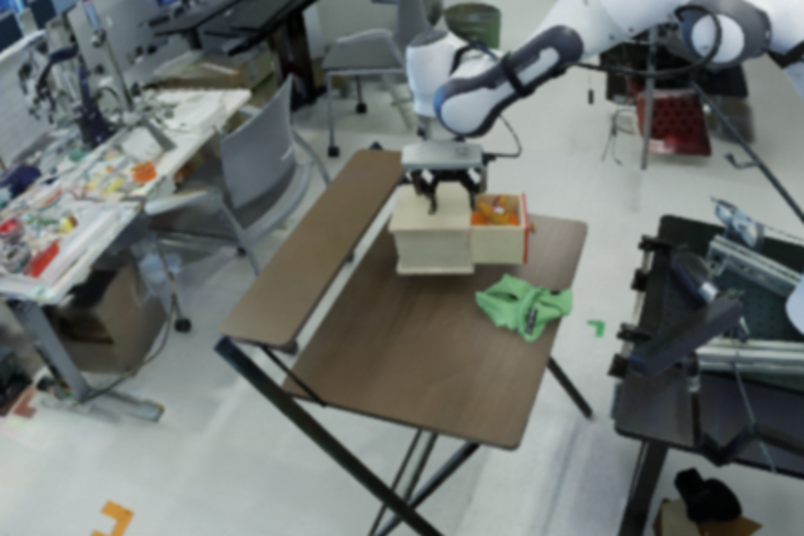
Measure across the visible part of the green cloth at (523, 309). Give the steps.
Actual span ≈ 15.6 cm
Edge pixels: (475, 298), (556, 317)
Span in pixels = √((556 − 475)² + (317 − 298)²) = 83 px
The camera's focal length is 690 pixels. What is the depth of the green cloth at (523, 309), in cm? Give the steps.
Distance = focal length × actual span / span in pixels = 690 × 15.6 / 83 = 129.7 cm
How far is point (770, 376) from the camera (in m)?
1.041
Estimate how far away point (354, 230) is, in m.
1.338
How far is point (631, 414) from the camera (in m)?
1.052
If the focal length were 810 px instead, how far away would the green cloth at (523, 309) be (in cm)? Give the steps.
Distance = focal length × actual span / span in pixels = 810 × 15.6 / 83 = 152.2 cm
